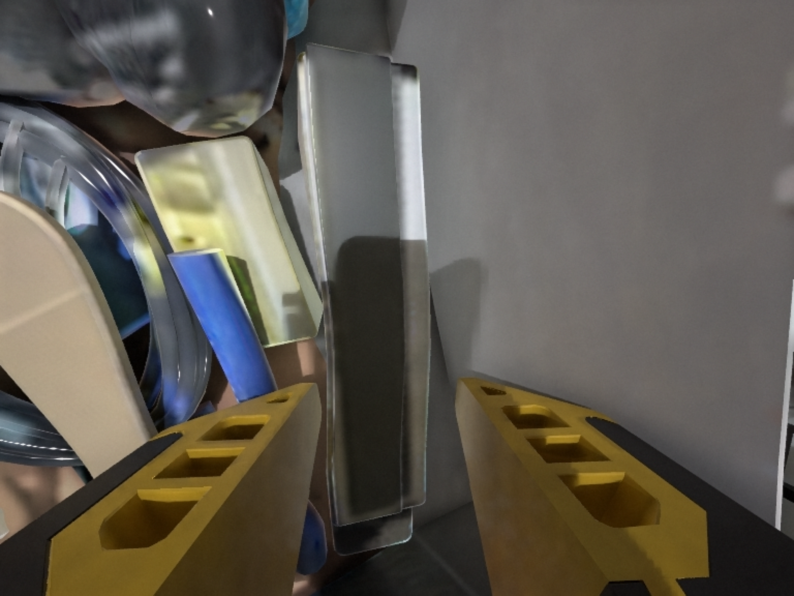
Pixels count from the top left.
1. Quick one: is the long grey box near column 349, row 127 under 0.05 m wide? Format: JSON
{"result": true}
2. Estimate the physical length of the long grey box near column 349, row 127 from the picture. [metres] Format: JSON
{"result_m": 0.141}
